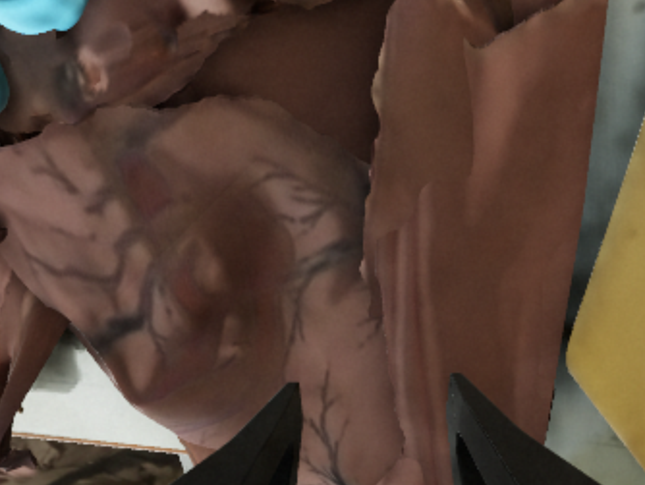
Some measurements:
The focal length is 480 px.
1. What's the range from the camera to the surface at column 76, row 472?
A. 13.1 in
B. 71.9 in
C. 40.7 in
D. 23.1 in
C. 40.7 in
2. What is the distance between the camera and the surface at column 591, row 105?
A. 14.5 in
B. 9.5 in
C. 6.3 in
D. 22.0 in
C. 6.3 in
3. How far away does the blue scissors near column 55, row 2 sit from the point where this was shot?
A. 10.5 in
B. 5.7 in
B. 5.7 in
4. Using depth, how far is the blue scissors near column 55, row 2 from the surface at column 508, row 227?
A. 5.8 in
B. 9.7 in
A. 5.8 in
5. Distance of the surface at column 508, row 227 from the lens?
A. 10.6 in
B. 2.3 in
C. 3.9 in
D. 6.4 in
D. 6.4 in
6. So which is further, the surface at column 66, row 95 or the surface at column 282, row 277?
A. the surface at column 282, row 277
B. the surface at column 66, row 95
A. the surface at column 282, row 277
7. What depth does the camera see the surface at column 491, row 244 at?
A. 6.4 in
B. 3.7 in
A. 6.4 in
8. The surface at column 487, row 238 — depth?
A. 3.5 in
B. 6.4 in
B. 6.4 in
